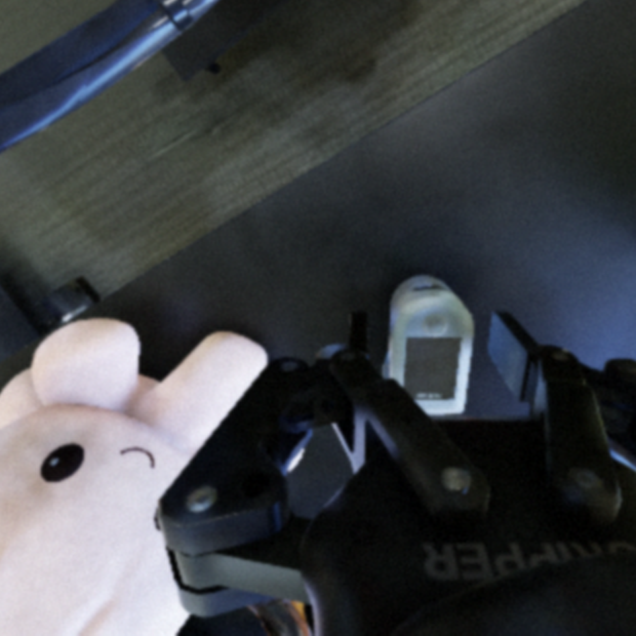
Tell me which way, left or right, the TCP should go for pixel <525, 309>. right
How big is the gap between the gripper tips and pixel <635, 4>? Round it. 0.16 m
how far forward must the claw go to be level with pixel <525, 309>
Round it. 0.02 m
